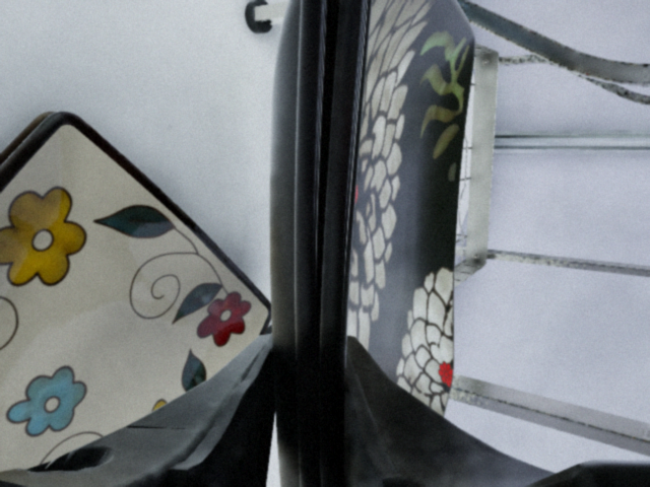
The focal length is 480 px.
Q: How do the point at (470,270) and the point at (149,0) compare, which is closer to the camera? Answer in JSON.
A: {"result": "point at (149,0)"}
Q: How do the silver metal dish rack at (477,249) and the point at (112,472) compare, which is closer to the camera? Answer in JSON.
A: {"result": "point at (112,472)"}
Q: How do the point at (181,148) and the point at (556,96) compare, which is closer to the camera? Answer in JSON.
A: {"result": "point at (181,148)"}
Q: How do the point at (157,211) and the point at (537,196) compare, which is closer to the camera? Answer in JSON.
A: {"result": "point at (157,211)"}
